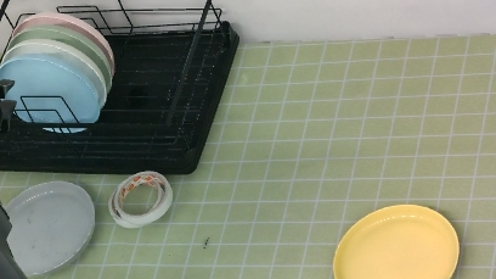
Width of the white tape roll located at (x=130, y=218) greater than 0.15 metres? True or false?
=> false
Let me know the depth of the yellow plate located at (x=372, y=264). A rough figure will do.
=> The camera is 2.5 metres from the yellow plate located at (x=372, y=264).
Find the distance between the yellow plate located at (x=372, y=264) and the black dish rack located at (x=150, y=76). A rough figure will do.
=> It's about 0.6 metres.
